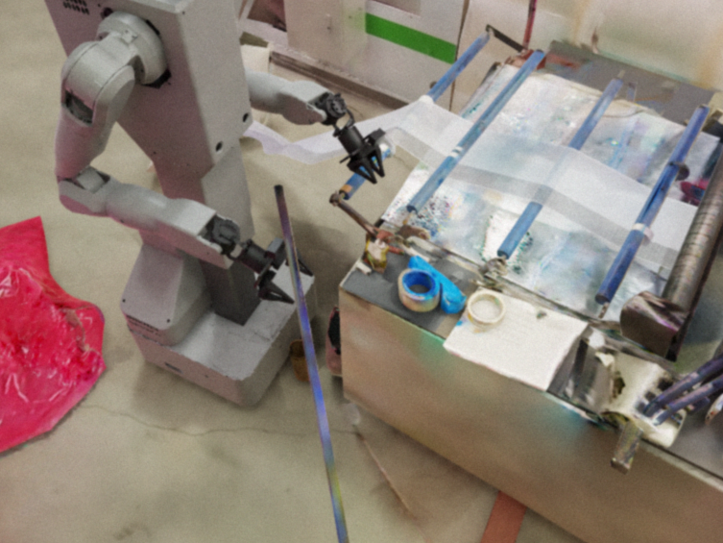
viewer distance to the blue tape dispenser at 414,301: 1.7 m
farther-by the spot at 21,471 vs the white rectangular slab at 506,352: 0.6 m
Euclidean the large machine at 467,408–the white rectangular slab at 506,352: 0.3 m
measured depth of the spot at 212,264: 2.2 m
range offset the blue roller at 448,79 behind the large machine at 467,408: 0.3 m
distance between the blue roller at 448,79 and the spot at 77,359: 1.6 m
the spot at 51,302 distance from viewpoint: 2.6 m
